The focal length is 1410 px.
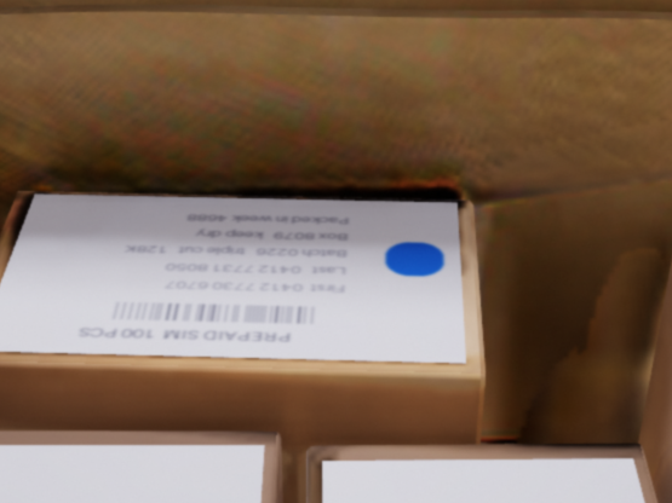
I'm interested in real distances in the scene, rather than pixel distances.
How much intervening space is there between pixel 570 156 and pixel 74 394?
0.098 meters

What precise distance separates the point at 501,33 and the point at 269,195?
0.173 feet

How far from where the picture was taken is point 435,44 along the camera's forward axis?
24.1 centimetres

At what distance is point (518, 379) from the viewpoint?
11.03 inches

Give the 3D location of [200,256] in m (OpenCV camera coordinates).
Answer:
(-0.023, 0.001, 0.239)

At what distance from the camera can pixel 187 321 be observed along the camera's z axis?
225 mm

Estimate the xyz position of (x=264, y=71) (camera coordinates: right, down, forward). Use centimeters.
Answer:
(-1.2, -3.1, 24.5)

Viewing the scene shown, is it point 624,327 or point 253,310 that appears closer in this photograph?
point 253,310

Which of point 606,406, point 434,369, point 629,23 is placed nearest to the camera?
point 434,369

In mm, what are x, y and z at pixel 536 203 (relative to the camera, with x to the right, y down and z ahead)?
(37, -9, 259)

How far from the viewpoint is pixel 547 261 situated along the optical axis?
0.872 feet

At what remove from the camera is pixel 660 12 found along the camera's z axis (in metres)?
0.239

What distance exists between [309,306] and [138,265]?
31 mm

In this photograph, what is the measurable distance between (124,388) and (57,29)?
6.5cm

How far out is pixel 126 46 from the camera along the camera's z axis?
244mm

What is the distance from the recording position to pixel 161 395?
8.67 inches

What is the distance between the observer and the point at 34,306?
0.749 feet

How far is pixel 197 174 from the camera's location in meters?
0.258

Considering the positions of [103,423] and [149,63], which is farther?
[149,63]

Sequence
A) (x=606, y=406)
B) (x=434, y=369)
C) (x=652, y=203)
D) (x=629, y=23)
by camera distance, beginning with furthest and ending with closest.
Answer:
(x=606, y=406), (x=652, y=203), (x=629, y=23), (x=434, y=369)

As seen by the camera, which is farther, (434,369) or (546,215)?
(546,215)

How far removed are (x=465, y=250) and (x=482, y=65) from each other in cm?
3.2

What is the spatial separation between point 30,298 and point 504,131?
0.287ft
